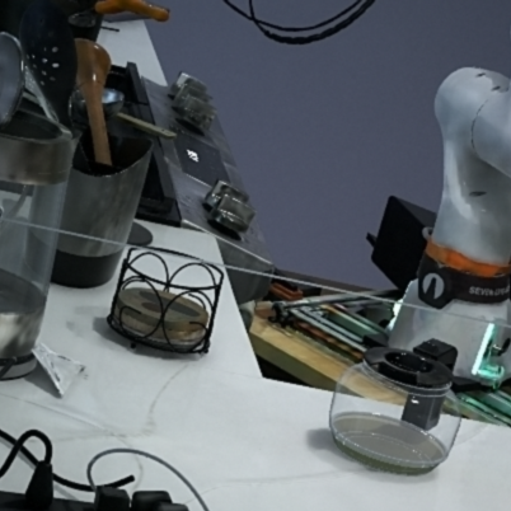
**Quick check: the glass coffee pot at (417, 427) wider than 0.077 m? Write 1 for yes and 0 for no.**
1

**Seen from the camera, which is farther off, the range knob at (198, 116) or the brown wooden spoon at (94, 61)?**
range knob

